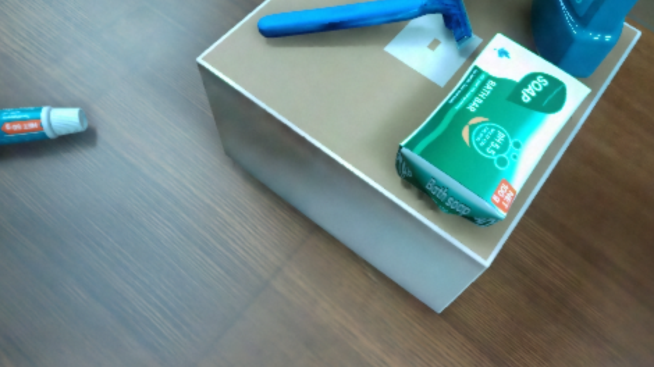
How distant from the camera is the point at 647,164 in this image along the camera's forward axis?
367mm

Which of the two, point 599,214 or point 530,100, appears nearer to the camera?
point 530,100

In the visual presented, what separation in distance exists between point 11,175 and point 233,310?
0.578ft

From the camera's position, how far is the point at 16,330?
0.302m

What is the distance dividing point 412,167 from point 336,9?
104mm

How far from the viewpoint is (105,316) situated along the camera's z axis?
1.008 feet

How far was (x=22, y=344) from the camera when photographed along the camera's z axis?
299 mm

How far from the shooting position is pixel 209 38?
0.404 metres

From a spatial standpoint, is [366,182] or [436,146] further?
[366,182]

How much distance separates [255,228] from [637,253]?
0.877ft

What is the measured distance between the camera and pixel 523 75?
0.765 ft

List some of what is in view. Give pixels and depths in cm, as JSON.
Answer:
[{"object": "teal toothpaste tube", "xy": [13, 127], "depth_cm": 33.9}]

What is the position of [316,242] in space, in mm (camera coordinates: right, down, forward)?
(-6, 40, 332)

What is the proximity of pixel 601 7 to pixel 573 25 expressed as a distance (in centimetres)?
1.7

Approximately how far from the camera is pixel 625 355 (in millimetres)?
305

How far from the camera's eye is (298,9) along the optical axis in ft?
0.930

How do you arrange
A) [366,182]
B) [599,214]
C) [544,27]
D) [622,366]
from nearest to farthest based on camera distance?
[366,182], [544,27], [622,366], [599,214]

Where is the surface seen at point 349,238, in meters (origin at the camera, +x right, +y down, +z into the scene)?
(0.015, 0.035, 0.314)
